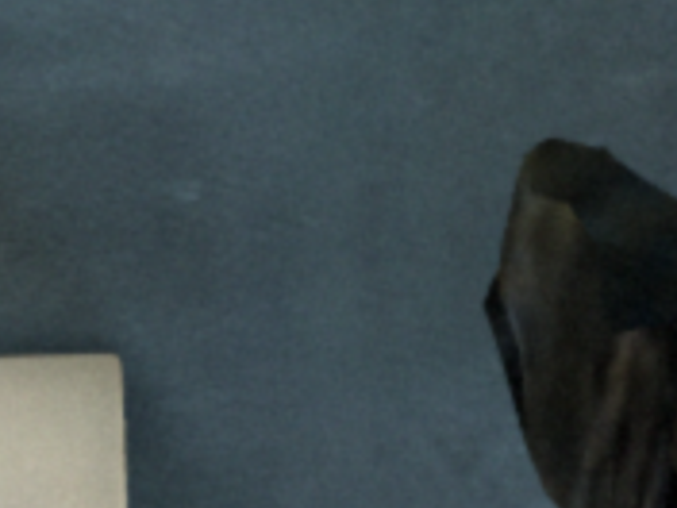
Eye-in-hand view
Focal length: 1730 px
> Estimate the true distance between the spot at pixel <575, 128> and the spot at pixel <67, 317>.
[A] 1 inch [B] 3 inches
B
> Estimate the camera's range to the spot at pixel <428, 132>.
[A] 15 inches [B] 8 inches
B
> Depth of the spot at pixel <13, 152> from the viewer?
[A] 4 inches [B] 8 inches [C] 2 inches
B
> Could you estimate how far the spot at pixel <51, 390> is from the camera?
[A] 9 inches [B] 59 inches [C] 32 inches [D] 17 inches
A
